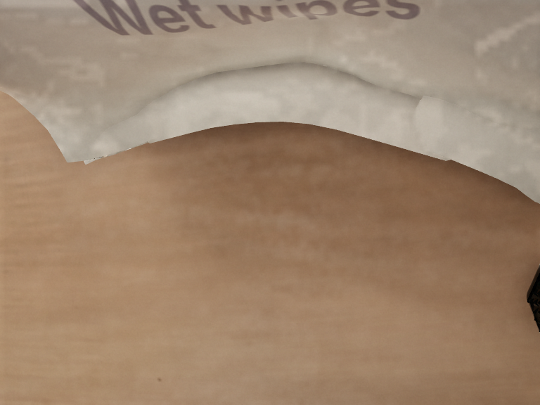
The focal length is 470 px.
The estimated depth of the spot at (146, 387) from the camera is 15.5cm.
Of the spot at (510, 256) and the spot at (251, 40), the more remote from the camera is the spot at (510, 256).
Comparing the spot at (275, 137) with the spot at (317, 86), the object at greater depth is the spot at (275, 137).
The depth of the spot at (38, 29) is 6.3cm.
